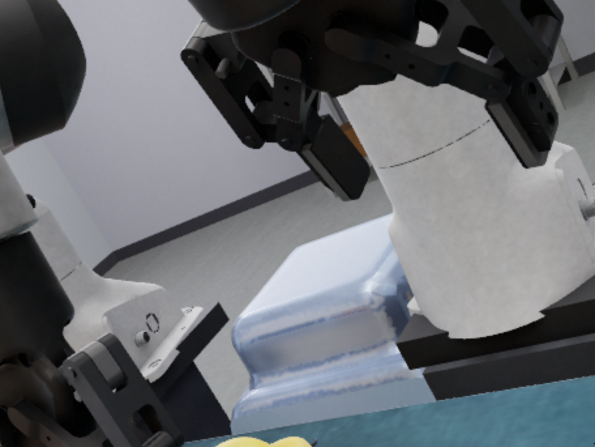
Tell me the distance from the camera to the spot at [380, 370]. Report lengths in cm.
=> 83.3 cm
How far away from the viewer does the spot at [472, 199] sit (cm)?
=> 61.9 cm
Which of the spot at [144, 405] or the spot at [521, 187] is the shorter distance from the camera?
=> The spot at [144, 405]
